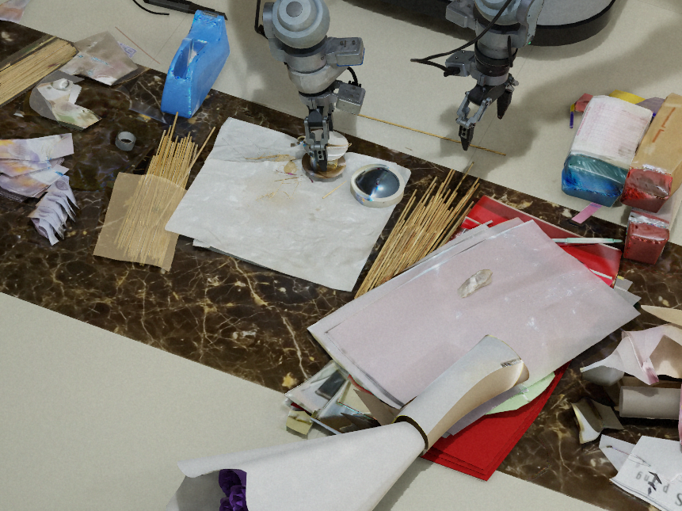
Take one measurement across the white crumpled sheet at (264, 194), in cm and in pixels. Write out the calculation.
Actual size ~ 33.1 cm
Edges: (197, 174), (381, 231)
Size in the image = sqrt((381 - 197)**2 + (231 - 174)**2) = 193 px
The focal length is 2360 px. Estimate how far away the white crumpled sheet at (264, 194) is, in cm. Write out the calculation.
Depth = focal length * actual size / size in the image = 2360 * 33.1 / 193 = 404.7 cm
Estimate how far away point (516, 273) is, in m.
3.87
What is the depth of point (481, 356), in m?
3.61
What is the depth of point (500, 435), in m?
3.64
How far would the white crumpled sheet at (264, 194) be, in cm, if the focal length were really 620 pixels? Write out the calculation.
Depth = focal length * actual size / size in the image = 620 * 33.1 / 193 = 106.3 cm
